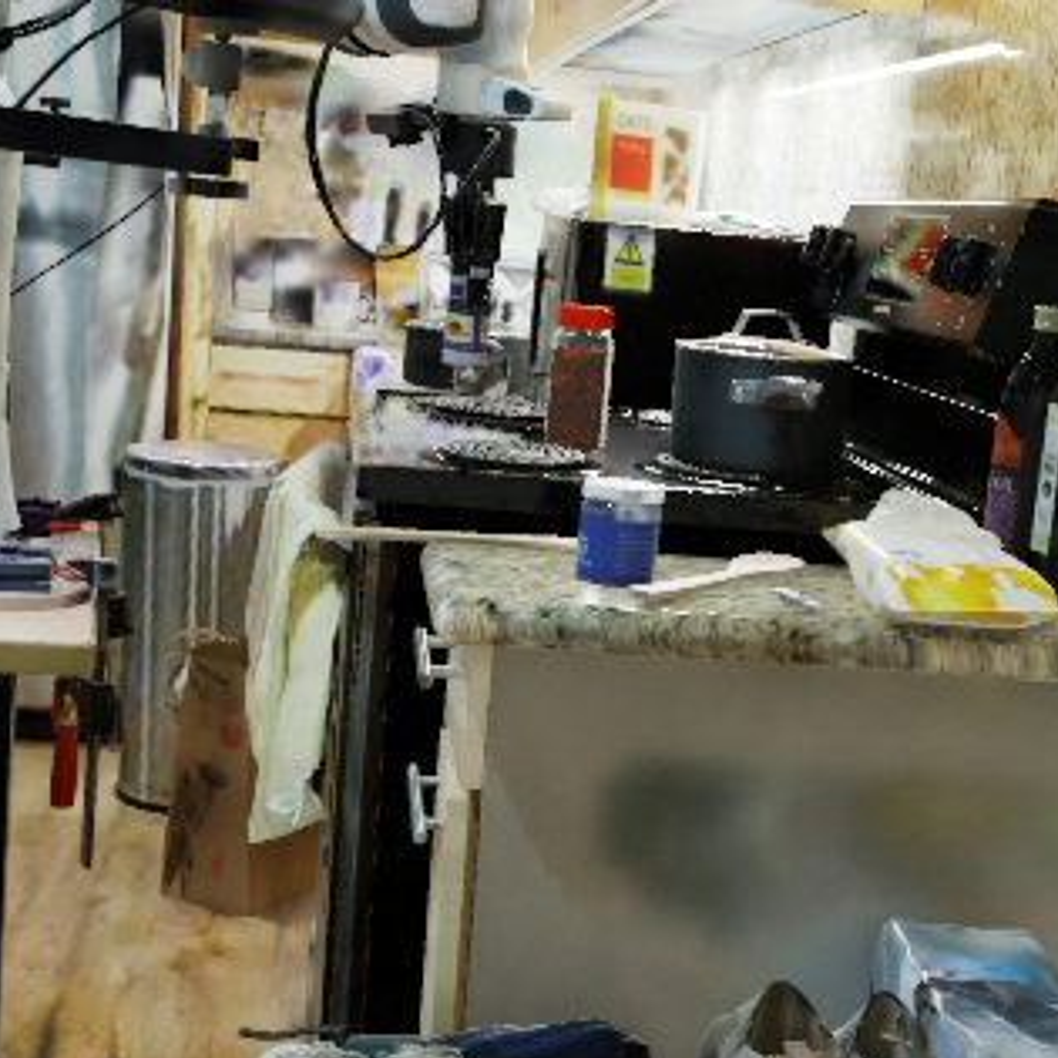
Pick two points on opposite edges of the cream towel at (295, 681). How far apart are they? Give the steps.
Real span ≈ 33.0 cm
Edges: (281, 835), (313, 493)
Span in the image = sqrt((313 - 281)^2 + (835 - 493)^2) = 343 px
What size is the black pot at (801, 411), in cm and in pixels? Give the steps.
Real span ≈ 16.9 cm
Edges: (672, 406), (846, 424)
Span in the image = sqrt((846 - 672)^2 + (424 - 406)^2) = 175 px
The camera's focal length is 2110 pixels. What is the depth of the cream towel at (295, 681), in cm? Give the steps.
Depth = focal length * real span / span in the image = 2110 * 33.0 / 343 = 203.0 cm
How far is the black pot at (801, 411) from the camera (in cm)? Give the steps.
Depth = focal length * real span / span in the image = 2110 * 16.9 / 175 = 203.8 cm
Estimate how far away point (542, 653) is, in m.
1.68
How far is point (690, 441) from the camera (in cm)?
202.7
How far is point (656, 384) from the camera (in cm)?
270.2
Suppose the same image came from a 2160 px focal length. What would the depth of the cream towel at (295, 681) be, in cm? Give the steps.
Depth = focal length * real span / span in the image = 2160 * 33.0 / 343 = 207.8 cm
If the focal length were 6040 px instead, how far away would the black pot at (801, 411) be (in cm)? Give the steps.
Depth = focal length * real span / span in the image = 6040 * 16.9 / 175 = 583.3 cm
